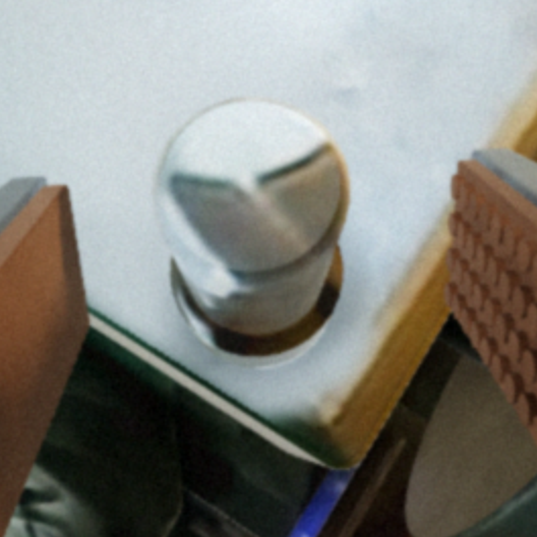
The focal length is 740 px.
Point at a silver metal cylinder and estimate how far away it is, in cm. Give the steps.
Pixel: (234, 169)
Opposite edges: (161, 231), (341, 231)
Apparent size = 341 - 161 = 180 px
Real size ~ 2.0 cm
Distance from the camera = focal length * real size / apparent size = 740 * 2.0 / 180 = 8.2 cm
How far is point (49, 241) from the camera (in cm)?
8.3
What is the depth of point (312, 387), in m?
0.138
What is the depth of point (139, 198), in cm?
14.6
